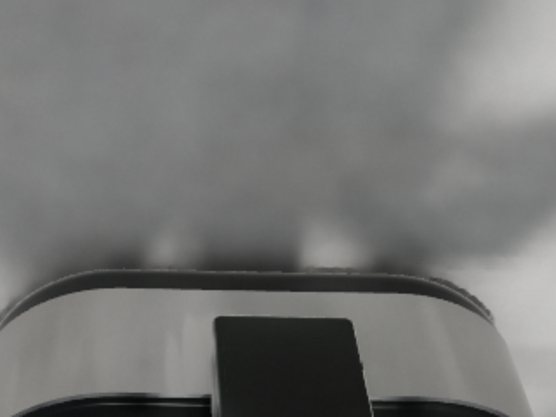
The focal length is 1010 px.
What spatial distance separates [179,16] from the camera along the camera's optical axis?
21.0cm

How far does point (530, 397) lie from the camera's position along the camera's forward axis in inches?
11.71

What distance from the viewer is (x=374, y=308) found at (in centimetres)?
24.5

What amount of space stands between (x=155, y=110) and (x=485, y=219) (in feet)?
0.28

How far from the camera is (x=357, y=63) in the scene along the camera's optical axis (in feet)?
0.73

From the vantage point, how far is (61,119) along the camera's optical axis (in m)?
0.22

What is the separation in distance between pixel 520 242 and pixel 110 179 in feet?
0.34

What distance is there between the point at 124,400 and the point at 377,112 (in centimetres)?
8.5

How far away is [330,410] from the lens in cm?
16.9

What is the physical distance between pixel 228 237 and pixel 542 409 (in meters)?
0.12

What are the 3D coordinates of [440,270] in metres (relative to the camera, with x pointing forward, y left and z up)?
(0.263, -0.041, -0.016)

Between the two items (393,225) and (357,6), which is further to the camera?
(393,225)

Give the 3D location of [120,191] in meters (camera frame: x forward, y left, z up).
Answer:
(0.237, 0.037, 0.004)

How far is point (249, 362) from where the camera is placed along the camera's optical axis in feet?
0.58

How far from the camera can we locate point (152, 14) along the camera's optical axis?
0.21 meters

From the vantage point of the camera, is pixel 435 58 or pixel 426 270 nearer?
pixel 435 58

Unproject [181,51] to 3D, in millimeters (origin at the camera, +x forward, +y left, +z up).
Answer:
(215, 21, 34)

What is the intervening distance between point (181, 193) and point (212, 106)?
0.084 feet

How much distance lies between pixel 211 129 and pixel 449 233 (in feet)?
0.22

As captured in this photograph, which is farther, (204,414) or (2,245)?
(2,245)

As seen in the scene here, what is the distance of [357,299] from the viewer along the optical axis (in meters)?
0.25
